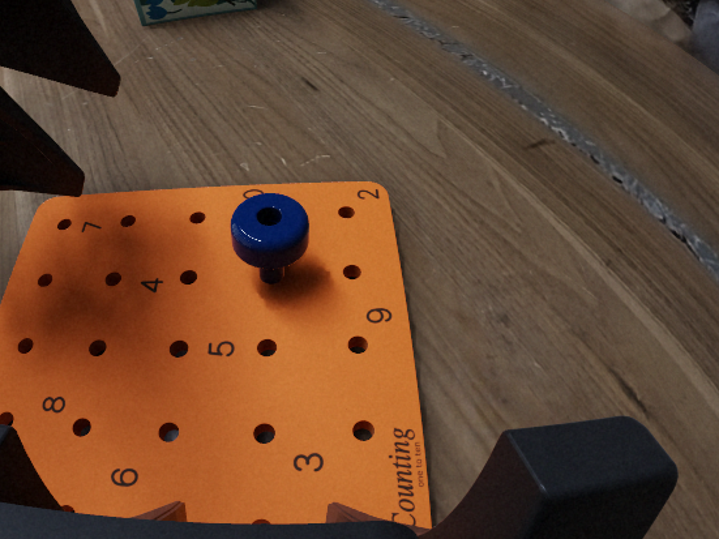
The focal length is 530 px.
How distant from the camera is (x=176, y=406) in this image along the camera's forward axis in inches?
8.15

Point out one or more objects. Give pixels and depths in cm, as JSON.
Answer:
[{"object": "blue peg toy", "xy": [281, 244], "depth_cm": 21.3}]

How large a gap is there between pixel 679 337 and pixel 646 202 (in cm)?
10.0

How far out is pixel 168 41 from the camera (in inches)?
16.26

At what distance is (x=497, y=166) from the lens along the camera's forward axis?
0.324 metres

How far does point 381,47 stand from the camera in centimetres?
40.9

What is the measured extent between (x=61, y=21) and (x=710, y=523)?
37.4cm

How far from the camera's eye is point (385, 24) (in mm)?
437

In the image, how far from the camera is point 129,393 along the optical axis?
20.8 centimetres

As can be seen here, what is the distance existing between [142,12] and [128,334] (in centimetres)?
34.2

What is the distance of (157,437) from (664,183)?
0.347 metres

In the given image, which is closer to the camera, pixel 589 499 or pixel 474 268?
pixel 589 499

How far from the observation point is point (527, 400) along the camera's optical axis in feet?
0.753

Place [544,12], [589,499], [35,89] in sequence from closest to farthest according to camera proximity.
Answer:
[589,499]
[35,89]
[544,12]

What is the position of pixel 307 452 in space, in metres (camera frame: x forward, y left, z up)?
(0.199, 0.019, -0.071)

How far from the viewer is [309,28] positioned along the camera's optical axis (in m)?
0.427

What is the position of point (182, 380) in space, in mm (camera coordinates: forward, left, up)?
(214, 75, -48)

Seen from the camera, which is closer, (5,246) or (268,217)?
(268,217)
